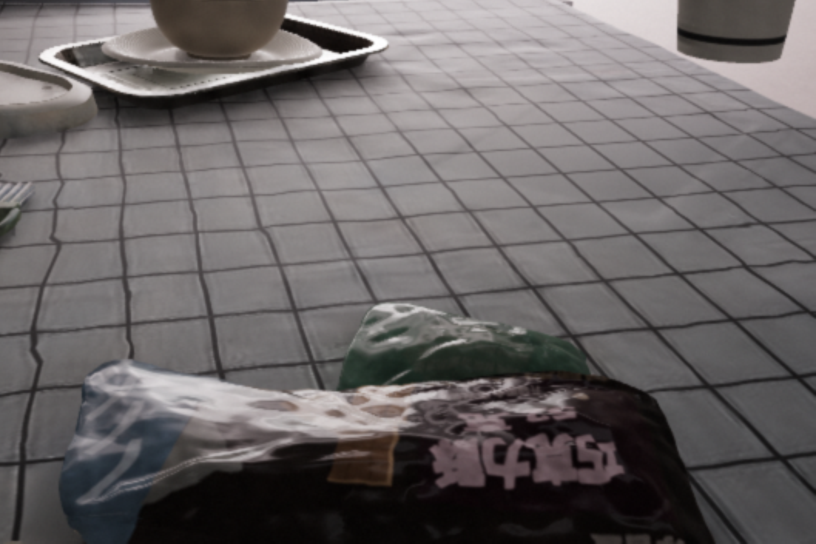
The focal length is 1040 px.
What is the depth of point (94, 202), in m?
0.59
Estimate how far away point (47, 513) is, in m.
0.34
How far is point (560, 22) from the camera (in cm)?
102.7
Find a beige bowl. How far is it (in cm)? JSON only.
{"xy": [190, 13], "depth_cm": 79.6}
